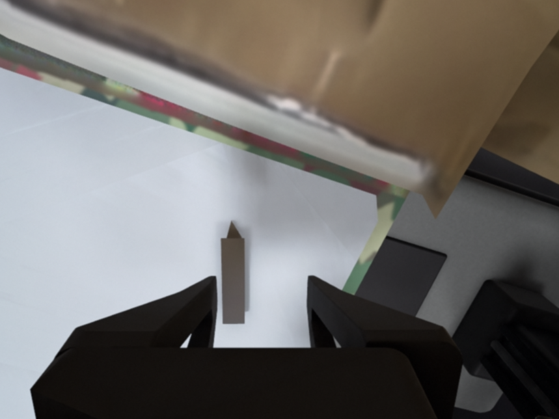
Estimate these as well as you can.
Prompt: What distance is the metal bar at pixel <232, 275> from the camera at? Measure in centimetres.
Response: About 20.8 cm.

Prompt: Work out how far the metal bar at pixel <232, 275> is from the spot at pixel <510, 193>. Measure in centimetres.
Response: About 68.0 cm.

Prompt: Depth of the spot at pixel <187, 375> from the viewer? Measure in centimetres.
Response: About 7.4 cm.

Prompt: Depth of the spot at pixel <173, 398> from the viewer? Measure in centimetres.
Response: About 7.1 cm.

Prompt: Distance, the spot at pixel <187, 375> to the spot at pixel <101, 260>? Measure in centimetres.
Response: About 15.8 cm.

